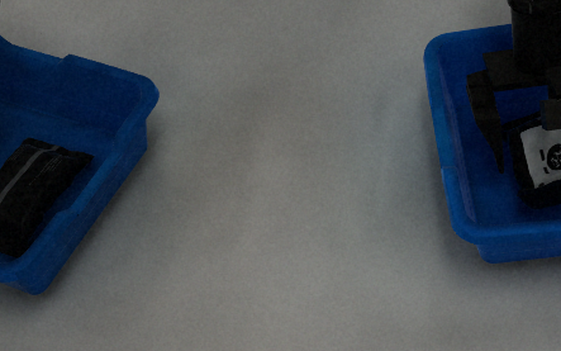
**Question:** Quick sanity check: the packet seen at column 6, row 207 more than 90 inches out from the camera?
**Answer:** No.

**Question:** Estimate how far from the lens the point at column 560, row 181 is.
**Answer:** 33.1 inches.

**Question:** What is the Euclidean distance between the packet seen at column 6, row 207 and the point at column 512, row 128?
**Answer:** 18.7 inches.

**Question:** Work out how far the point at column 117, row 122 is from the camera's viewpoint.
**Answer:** 39.5 inches.

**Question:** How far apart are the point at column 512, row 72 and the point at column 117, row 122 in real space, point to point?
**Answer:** 15.7 inches.

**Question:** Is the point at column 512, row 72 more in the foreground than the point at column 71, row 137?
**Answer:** Yes.

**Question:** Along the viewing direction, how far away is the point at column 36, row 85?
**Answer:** 40.7 inches.

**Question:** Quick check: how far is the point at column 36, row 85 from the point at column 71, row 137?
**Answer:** 2.6 inches.

